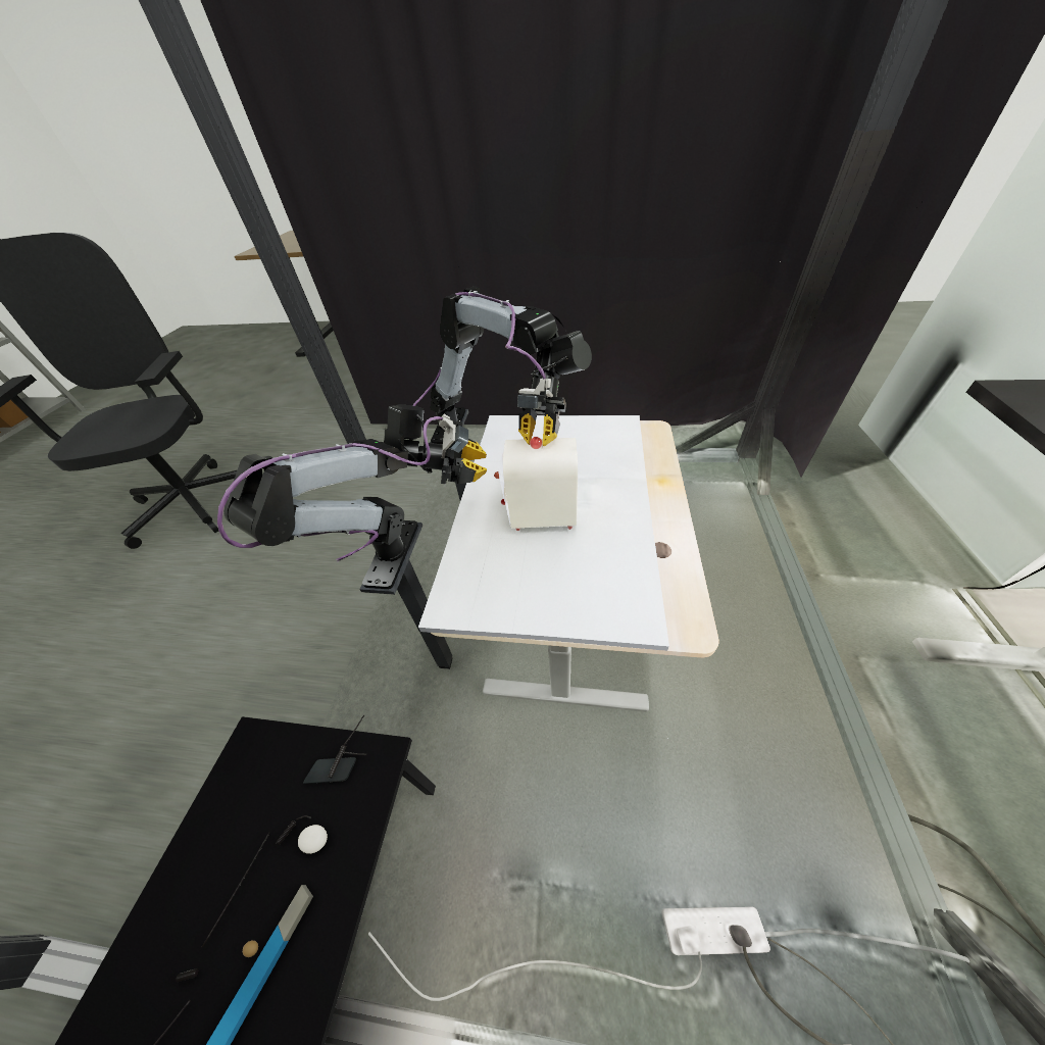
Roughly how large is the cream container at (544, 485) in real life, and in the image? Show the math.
Actual size ≈ 16.6 cm
Opposite edges: (501, 483), (577, 483)
Size in pixels = 577 - 501 = 76 px
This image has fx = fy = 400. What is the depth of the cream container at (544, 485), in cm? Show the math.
Distance from the camera = focal length * actual size / size in pixels = 400 * 16.6 / 76 = 87.4 cm
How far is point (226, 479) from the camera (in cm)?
209.1
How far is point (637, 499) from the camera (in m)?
1.050
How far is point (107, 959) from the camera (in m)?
0.703
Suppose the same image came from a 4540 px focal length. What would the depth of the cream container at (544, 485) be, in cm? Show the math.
Distance from the camera = focal length * actual size / size in pixels = 4540 * 16.6 / 76 = 991.6 cm
